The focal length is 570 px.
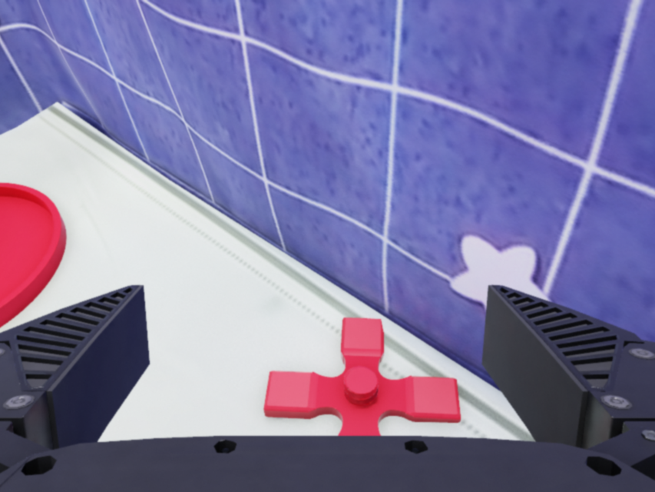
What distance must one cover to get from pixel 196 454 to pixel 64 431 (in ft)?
0.215

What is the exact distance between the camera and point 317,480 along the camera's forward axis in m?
0.066

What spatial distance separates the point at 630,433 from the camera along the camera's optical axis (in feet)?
0.331

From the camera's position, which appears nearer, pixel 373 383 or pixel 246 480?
pixel 246 480

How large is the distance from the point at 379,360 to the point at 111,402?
27.1 cm

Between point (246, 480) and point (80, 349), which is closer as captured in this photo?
point (246, 480)

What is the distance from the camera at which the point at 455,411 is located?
366 millimetres

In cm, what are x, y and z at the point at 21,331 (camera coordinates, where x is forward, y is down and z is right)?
(14.2, 2.2, -7.8)

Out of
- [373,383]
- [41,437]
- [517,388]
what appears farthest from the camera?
[373,383]

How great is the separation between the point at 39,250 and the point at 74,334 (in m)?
0.405

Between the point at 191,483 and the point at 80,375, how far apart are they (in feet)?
0.249

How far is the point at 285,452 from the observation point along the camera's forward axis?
0.071 meters

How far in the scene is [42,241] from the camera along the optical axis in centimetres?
50.5

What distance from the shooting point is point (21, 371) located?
0.401 ft

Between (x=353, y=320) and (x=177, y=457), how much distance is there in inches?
14.00

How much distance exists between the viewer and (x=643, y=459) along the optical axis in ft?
0.309

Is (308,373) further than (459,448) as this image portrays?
Yes

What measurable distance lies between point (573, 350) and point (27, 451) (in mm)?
116

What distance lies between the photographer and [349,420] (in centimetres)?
36.6

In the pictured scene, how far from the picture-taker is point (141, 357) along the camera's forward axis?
175 millimetres

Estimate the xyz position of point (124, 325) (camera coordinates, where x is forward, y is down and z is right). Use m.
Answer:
(0.159, 0.023, -0.057)

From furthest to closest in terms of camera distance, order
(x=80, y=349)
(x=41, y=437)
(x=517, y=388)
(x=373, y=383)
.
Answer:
(x=373, y=383)
(x=517, y=388)
(x=80, y=349)
(x=41, y=437)

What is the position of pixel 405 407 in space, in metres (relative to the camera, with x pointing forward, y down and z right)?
(0.371, 0.105, 0.050)
